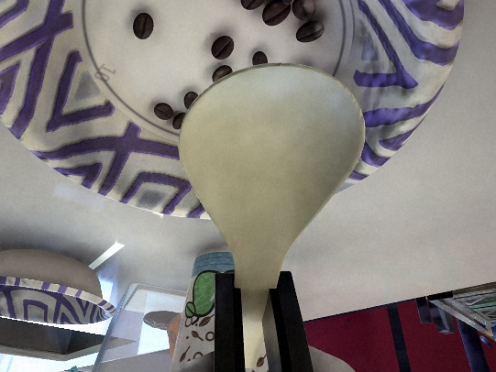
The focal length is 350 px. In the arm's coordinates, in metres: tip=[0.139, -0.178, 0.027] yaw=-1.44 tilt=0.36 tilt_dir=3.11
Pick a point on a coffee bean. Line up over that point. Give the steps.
Coffee bean: pixel (316, 27)
Where the gripper would land: (251, 104)
Error right in the image: about 0.018 m
Error up in the image: about 0.040 m
Image right, in the arm's axes = (cos(yaw), sin(yaw)) = (cos(-1.44), sin(-1.44)) = (0.130, -0.991)
Image up, in the arm's axes = (-sin(yaw), cos(yaw)) = (0.991, 0.130)
Move = error right * image right + error up * image up = 0.018 * (0.130, -0.991) + 0.040 * (0.991, 0.130) = (0.042, -0.013) m
Target = tip + move = (0.139, -0.178) + (0.042, -0.013) = (0.181, -0.191) m
Length of the move = sqrt(0.042^2 + (-0.013)^2) = 0.044 m
Lined up already (within 0.02 m)? 0.044 >= 0.02, so no
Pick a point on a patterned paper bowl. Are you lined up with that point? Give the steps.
Patterned paper bowl: pixel (59, 300)
Where the gripper would land: (251, 104)
Error right in the image: about -0.191 m
Error up in the image: about -0.287 m
Image right, in the arm's axes = (cos(yaw), sin(yaw)) = (cos(-1.44), sin(-1.44)) = (0.130, -0.991)
Image up, in the arm's axes = (-sin(yaw), cos(yaw)) = (0.991, 0.130)
Move = error right * image right + error up * image up = -0.191 * (0.130, -0.991) + (-0.287) * (0.991, 0.130) = (-0.309, 0.152) m
Target = tip + move = (0.139, -0.178) + (-0.309, 0.152) = (-0.170, -0.026) m
Length of the move = sqrt((-0.309)^2 + 0.152^2) = 0.344 m
Lined up (within 0.02 m)? 0.344 >= 0.02, so no
